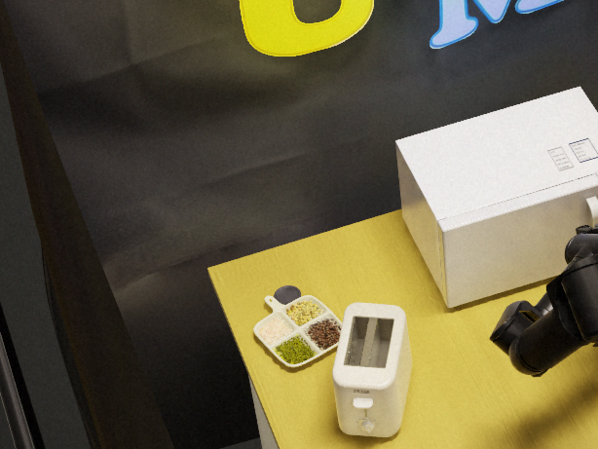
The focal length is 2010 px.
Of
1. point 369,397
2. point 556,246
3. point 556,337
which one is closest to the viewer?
point 556,337

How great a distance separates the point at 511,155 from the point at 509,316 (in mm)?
572

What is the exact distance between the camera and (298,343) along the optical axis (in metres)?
4.219

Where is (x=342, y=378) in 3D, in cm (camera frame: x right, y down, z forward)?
(8.5, 30.2, 393.8)

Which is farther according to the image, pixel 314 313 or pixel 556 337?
pixel 314 313

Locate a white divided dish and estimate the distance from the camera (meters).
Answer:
[280,330], 4.256 meters

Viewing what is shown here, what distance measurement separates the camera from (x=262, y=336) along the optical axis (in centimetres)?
425.1

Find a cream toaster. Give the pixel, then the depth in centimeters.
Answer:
(363, 334), 408.8 centimeters

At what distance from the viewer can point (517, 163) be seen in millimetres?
4191

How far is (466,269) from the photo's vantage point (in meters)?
4.173

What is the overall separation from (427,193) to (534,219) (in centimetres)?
22.7

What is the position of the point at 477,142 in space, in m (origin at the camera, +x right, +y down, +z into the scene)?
(0.378, -0.173, 4.248)

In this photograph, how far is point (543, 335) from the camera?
3569 mm

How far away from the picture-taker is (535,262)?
13.858ft

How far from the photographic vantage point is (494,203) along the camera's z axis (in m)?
4.113

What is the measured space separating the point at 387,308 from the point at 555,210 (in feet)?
1.345

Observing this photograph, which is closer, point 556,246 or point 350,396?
point 350,396

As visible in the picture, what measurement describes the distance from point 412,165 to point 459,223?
0.668 feet

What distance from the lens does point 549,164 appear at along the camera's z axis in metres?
4.178
